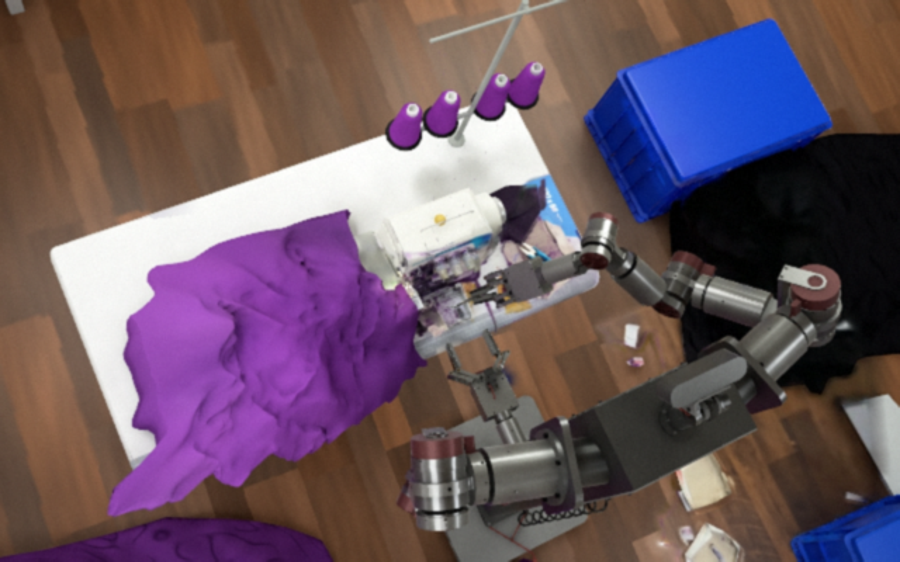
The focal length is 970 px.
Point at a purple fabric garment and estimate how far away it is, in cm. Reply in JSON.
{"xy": [236, 381], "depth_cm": 202.1}
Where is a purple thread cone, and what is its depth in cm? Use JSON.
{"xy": [532, 85], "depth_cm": 224.0}
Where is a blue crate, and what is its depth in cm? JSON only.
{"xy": [656, 165], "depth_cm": 310.9}
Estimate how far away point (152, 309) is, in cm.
203.9
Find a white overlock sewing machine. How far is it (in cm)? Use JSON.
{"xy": [397, 236], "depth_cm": 208.4}
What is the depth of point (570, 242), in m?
2.420
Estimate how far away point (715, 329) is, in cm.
319.3
